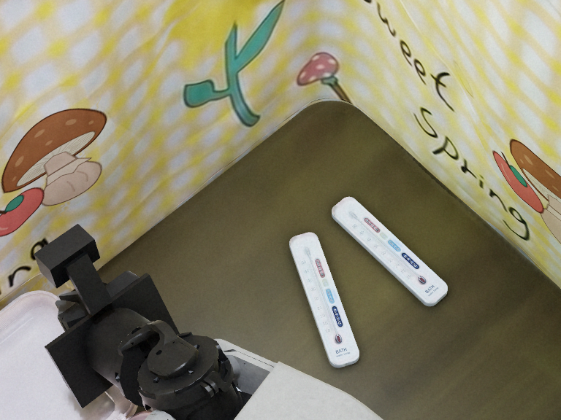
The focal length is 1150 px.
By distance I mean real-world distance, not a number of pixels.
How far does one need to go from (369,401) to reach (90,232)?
0.303 metres

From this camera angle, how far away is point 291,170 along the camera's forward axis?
1195 mm

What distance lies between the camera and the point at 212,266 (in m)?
1.144

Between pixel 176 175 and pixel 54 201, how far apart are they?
0.184 m

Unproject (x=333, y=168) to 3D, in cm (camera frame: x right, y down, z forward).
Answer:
(5.5, -4.3, 119.6)

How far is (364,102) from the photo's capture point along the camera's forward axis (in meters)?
1.202

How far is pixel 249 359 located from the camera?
0.843 meters

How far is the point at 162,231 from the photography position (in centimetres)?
116.4

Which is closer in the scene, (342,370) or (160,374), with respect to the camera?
(160,374)

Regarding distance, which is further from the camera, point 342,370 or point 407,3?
point 342,370

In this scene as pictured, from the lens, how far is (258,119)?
117.7cm

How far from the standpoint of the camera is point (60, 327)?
1.023 meters

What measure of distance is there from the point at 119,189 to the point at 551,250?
388 millimetres

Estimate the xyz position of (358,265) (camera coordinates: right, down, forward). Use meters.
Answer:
(0.077, 0.055, 1.141)

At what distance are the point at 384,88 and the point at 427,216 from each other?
5.49 inches

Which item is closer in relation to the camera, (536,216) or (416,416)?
(536,216)

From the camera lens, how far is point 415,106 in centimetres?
106.7
